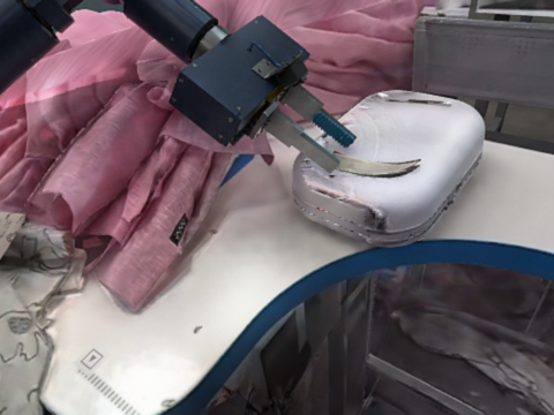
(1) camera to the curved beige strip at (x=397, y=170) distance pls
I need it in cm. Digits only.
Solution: 44.5
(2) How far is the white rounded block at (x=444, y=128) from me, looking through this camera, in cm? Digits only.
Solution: 50.1
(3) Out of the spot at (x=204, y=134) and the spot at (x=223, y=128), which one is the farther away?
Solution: spot at (x=204, y=134)
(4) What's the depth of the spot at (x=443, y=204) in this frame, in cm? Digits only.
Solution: 46.9
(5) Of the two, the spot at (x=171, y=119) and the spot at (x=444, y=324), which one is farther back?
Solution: spot at (x=444, y=324)
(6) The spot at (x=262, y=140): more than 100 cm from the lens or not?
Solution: no
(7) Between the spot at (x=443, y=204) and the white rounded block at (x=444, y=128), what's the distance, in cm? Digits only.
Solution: 9.2
